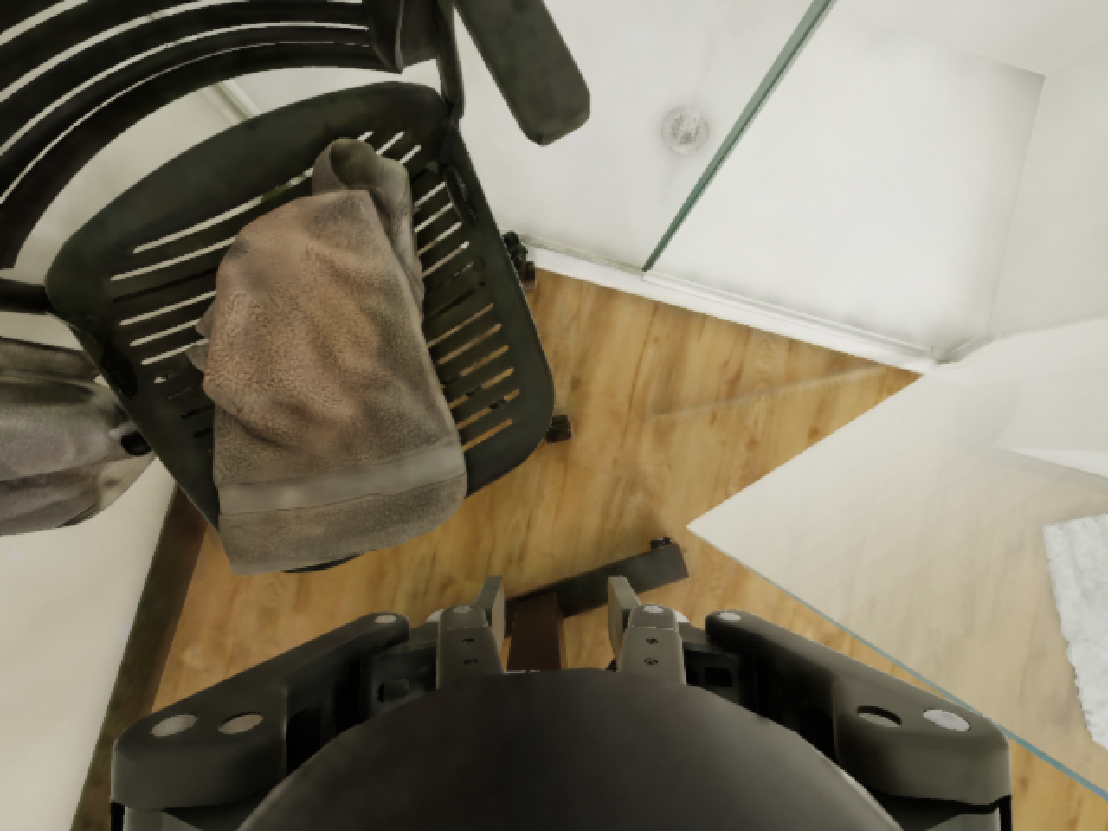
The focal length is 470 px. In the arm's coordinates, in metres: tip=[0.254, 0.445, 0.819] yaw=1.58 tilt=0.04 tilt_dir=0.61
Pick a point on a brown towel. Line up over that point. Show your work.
Brown towel: pixel (352, 430)
Going straight down, the gripper lands at: (545, 458)
Offset right in the picture ≈ -0.212 m
Offset up in the picture ≈ 0.063 m
Picture right, in the arm's axes = (cos(yaw), sin(yaw)) = (cos(1.58), sin(1.58)) = (-0.009, 1.000)
Picture up, in the arm's axes = (-sin(yaw), cos(yaw)) = (-1.000, -0.009)
Move = offset right × picture right + offset up × picture up = -0.212 × (-0.009, 1.000) + 0.063 × (-1.000, -0.009) = (-0.061, -0.213) m
Goal = tip + move = (0.254, 0.445) + (-0.061, -0.213) = (0.193, 0.232) m
Length of the move = √((-0.061)² + (-0.213)²) = 0.222 m
Lined up to begin with (within 0.02 m)? 0.222 ≥ 0.02, so no
